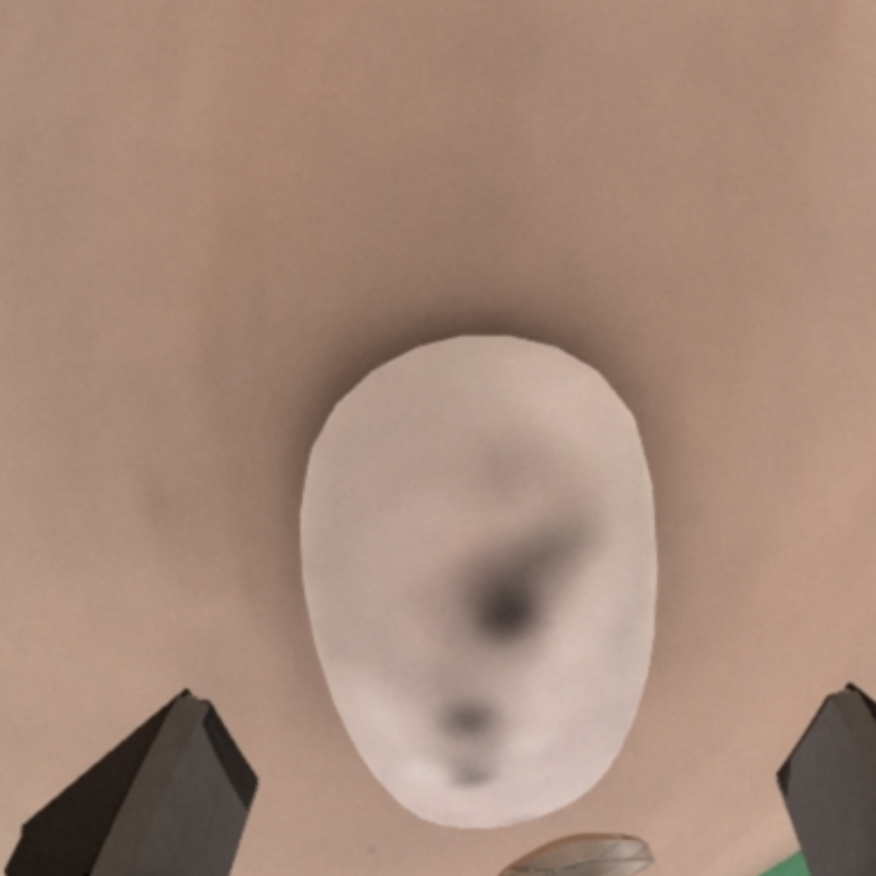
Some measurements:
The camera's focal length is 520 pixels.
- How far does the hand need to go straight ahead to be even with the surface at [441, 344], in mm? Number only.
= 5
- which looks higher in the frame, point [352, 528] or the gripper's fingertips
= point [352, 528]
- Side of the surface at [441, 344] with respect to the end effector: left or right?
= left
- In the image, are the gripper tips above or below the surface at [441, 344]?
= below
